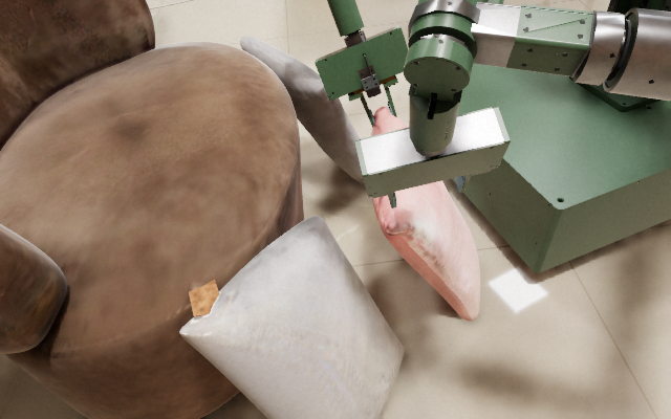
The distance from the camera to the light grey pillow at (265, 316) comes out to 59.4cm.
The distance from the camera to the point at (409, 345) comes out to 94.7cm.
The distance from the camera to the point at (191, 416) comes out to 80.2cm.
The distance from the camera to the point at (144, 136) comes out to 78.8cm.
The distance from the camera to the point at (495, 288) comes out to 102.1cm.
The distance from the camera to the point at (0, 10) comes out to 89.8cm.
Comparing the point at (489, 160) with the point at (221, 76), the object at greater depth is the point at (221, 76).
